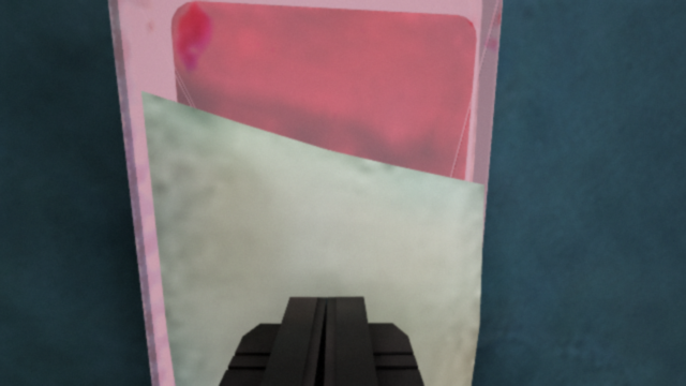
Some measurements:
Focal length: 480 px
If we only count the gripper's forward direction, how far is pixel (505, 160) from the fingertips? Use centimetres.

5.9 cm.

How far does the hand need to go straight ahead to be even with pixel (11, 292)? Use centimetres.

3.2 cm.

gripper axis vs pixel (258, 256): inside 0.85 cm? True or false?

False.

how much to move the arm left or right and up or down so it lines up with pixel (505, 160)
Use centimetres.

Right: 5.0 cm; up: 3.0 cm.

